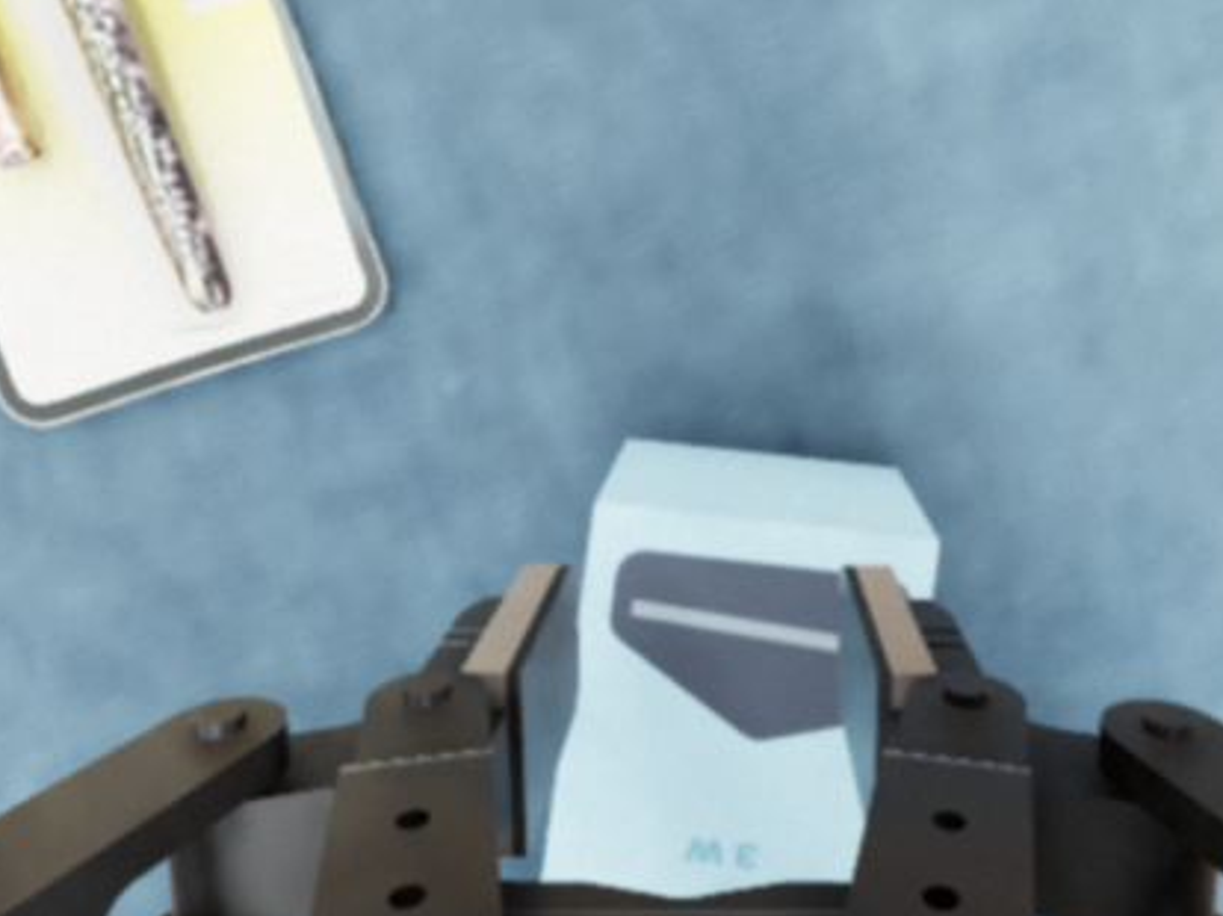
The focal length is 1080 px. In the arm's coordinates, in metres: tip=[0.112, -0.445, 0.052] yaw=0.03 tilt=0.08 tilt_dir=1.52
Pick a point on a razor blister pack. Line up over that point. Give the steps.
Razor blister pack: at (228, 229)
Where the gripper would land: (714, 537)
Error right in the image ≈ -0.121 m
Error up in the image ≈ 0.061 m
Image right, in the arm's axes = (cos(yaw), sin(yaw)) = (cos(0.03), sin(0.03)) = (1.000, 0.030)
Image up, in the arm's axes = (-sin(yaw), cos(yaw)) = (-0.030, 1.000)
Move = error right · image right + error up · image up = -0.121 · (1.000, 0.030) + 0.061 · (-0.030, 1.000) = (-0.123, 0.057) m
Goal = tip + move = (0.112, -0.445) + (-0.123, 0.057) = (-0.011, -0.388) m
Distance to move = √((-0.123)² + 0.057²) = 0.136 m
Lined up before the move (within 0.02 m)? 0.136 ≥ 0.02, so no
